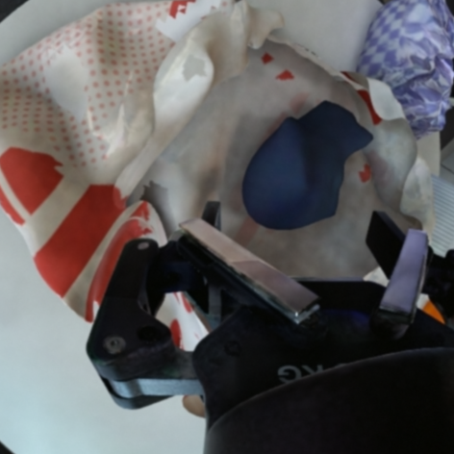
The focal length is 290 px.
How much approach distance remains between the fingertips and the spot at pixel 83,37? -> around 0.9 cm
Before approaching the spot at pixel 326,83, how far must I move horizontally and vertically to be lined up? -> 5.8 cm right, 7.3 cm up
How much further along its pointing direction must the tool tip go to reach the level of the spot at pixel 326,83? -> around 17.2 cm
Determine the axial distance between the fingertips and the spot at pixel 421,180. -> around 10.4 cm
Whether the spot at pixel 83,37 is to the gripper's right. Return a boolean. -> false
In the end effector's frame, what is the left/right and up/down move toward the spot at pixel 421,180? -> 15.4 cm right, 1.3 cm down
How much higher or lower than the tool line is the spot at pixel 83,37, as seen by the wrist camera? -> 10.8 cm up
